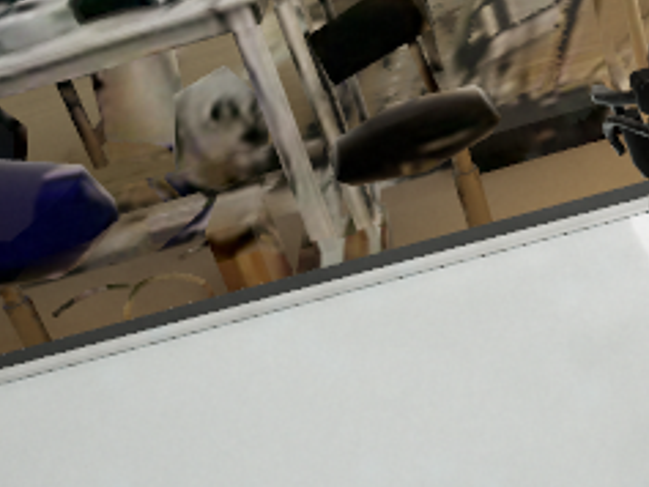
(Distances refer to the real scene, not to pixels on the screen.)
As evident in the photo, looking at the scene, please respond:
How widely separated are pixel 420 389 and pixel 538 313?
0.094 meters

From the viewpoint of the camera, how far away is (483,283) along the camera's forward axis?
0.735 m

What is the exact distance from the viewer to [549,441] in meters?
0.562

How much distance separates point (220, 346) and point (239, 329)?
0.067ft

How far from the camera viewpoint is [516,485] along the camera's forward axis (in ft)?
1.774

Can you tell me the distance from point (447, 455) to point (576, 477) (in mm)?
78

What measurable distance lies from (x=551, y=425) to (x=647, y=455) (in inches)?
2.44

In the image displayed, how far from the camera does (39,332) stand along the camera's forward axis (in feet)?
7.342

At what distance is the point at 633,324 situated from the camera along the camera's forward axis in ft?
2.065

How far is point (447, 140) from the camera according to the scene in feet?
6.303

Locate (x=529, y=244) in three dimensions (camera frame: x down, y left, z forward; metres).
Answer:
(0.001, -0.147, 0.761)

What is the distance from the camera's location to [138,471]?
67.4 cm

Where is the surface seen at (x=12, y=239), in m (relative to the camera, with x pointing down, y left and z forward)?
(-0.009, 0.550, 2.056)

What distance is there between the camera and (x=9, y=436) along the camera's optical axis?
768 millimetres

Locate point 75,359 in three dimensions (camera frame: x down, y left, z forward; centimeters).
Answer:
(8.5, 17.8, 83.2)

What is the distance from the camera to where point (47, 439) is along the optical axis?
0.747m
